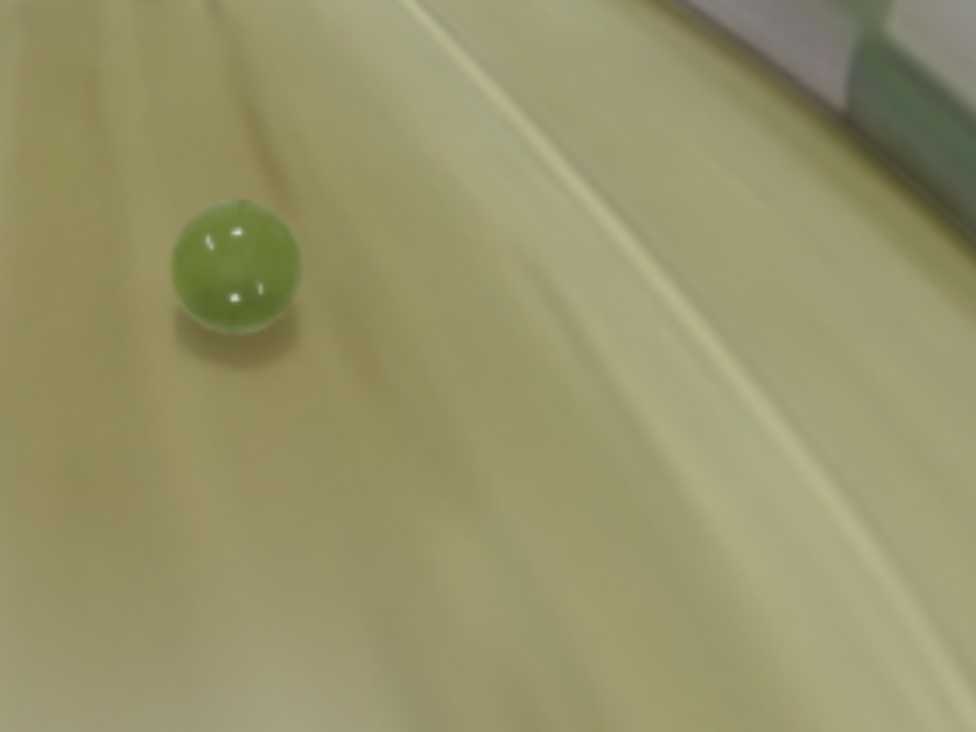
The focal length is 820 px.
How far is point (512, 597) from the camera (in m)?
0.068
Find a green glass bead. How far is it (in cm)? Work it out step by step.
Position in the image: (257, 271)
Opposite edges: (189, 219), (283, 313)
Size in the image = √((283 - 189)² + (313 - 219)²) = 133 px
Physical size ≈ 1.4 cm
Distance from the camera = focal length × physical size / size in the image = 820 × 1.4 / 133 = 8.6 cm
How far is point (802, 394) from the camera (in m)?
0.096
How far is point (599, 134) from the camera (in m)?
0.143
